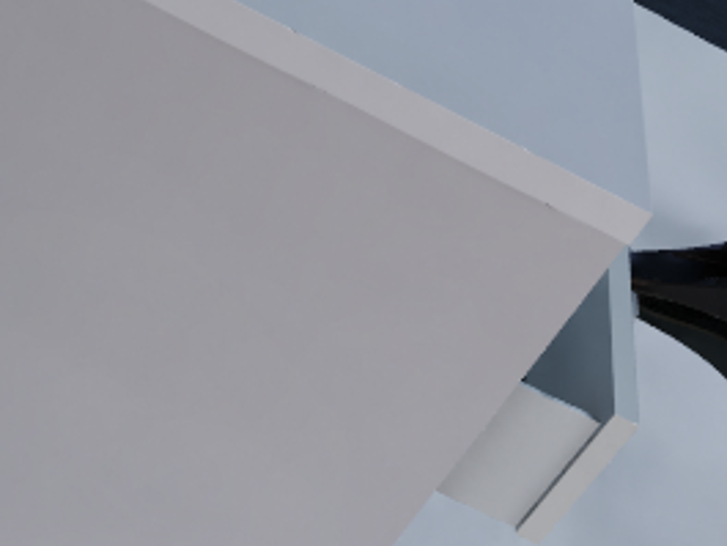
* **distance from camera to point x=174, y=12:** 54.0 centimetres
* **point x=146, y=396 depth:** 63.6 centimetres
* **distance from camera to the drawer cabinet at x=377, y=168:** 56.8 centimetres
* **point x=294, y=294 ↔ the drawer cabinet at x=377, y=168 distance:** 6.2 centimetres
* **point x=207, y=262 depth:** 59.7 centimetres
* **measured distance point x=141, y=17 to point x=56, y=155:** 6.3 centimetres
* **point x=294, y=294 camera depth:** 60.2 centimetres
